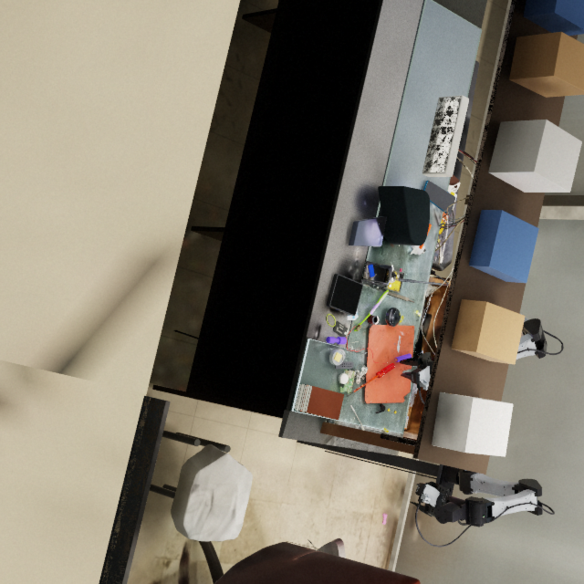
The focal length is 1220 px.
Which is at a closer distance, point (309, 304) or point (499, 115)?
point (499, 115)

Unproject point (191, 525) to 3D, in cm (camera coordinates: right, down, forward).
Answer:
(-35.0, 80.9, 424.5)

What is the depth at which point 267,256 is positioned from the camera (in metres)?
4.242

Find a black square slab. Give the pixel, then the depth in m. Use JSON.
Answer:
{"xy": [344, 288], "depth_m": 4.046}

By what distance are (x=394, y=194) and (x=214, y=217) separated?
0.912 meters

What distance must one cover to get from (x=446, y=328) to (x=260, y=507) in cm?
169.4

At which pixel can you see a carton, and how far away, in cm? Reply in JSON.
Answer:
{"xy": [484, 326], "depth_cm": 349.2}

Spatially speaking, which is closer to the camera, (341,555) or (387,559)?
(341,555)

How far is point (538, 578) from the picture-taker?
4.826m

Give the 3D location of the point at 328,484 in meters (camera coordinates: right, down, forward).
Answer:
(0.156, 0.814, 5.158)

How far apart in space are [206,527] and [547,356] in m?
1.658

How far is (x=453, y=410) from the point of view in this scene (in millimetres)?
3477

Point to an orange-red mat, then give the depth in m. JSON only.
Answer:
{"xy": [382, 349], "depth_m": 4.179}

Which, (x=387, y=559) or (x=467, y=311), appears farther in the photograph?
(x=387, y=559)

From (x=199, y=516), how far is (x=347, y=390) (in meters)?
0.703

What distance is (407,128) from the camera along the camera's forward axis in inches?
165.66

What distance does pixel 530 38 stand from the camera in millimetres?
3605

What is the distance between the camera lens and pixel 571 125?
525.8 cm

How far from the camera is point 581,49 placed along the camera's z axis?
358.7 cm

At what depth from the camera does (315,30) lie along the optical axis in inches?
171.40
